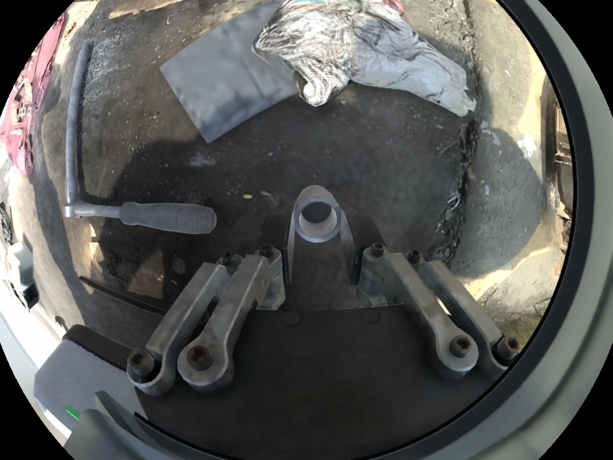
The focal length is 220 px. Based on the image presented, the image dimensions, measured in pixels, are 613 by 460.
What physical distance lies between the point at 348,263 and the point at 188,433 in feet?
0.283

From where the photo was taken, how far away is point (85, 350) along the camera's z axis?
0.212 meters

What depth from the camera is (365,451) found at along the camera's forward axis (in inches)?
0.95

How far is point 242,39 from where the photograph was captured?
172 mm

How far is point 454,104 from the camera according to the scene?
0.603 feet

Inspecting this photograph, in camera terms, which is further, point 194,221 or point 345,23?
point 194,221

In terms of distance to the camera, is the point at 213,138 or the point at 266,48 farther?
the point at 213,138

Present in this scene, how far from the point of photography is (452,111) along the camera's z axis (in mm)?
191

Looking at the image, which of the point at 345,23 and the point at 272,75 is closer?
the point at 345,23

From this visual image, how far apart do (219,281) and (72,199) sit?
0.358 meters

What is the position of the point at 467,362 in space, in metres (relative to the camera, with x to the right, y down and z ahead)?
(0.032, 0.027, 0.031)

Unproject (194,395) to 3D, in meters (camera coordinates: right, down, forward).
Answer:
(-0.023, 0.034, 0.034)

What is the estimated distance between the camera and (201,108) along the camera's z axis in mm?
197

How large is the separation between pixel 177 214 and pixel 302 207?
163 millimetres

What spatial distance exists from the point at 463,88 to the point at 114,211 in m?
0.448

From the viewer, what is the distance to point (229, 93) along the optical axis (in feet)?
0.635

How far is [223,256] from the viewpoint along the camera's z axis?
2.78 inches
